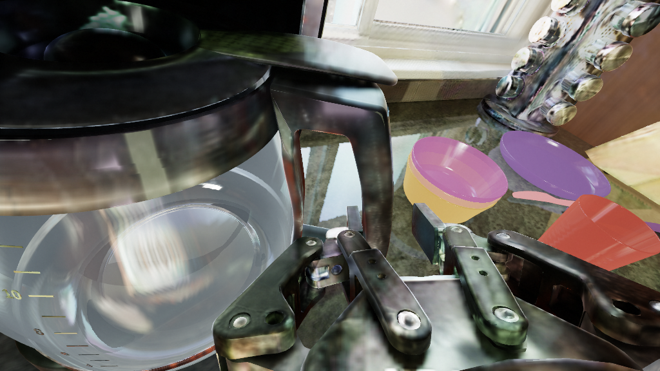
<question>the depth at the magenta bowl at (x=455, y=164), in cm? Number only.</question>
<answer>38.1</answer>
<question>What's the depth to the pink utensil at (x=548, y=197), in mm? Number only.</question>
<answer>417</answer>
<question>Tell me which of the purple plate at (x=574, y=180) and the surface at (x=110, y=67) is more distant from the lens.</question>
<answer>purple plate at (x=574, y=180)</answer>
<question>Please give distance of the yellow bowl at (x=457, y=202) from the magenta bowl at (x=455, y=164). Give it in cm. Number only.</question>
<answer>10.8</answer>
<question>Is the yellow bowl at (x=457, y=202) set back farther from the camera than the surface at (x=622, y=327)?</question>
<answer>yes</answer>
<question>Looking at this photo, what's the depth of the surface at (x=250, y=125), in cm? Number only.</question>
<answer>8.7</answer>
